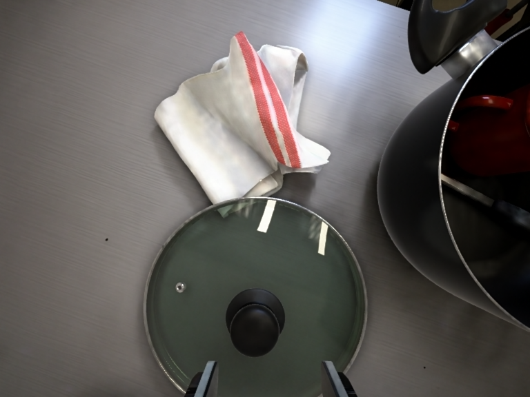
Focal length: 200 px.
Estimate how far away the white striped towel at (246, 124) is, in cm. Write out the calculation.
Real size ≈ 16.8 cm
Edges: (187, 165), (304, 85)
Size in pixels = √((304 - 187)² + (165 - 85)²) = 142 px
Depth = focal length × real size / size in pixels = 200 × 16.8 / 142 = 23.7 cm
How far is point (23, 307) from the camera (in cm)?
24.1
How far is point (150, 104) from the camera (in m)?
0.25
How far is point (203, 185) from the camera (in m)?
0.23
